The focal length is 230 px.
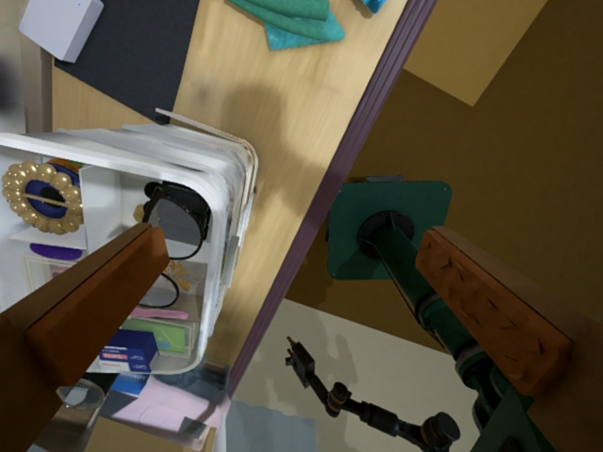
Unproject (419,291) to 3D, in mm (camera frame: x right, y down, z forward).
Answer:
(337, 184, 722)

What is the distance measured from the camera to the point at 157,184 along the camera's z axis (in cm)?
19.9

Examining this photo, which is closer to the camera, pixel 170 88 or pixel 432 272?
pixel 432 272

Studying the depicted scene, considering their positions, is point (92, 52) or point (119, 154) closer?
point (119, 154)

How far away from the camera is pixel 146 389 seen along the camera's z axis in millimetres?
568

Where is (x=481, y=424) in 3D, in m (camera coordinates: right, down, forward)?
(0.356, 0.393, 0.524)

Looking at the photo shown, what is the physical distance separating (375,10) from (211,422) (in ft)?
3.069

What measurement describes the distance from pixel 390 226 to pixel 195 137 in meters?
0.890

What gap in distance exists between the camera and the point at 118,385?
0.523 meters

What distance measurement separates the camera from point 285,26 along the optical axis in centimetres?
31.0

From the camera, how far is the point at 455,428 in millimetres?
769

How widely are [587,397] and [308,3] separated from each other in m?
0.417

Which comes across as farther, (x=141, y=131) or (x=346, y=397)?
(x=346, y=397)

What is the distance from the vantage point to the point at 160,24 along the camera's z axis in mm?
305

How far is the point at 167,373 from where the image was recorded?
27.3cm

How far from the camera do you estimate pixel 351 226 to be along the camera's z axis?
1055mm

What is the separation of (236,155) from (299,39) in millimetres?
202
